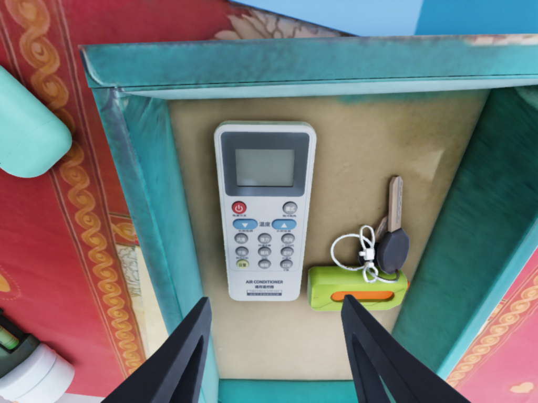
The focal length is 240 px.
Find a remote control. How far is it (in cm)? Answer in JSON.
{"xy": [276, 225], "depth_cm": 15.1}
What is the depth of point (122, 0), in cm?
11.2
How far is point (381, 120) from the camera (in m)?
0.137
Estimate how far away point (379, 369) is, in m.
0.077
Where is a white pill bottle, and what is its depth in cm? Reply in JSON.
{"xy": [62, 373], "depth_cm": 23.7}
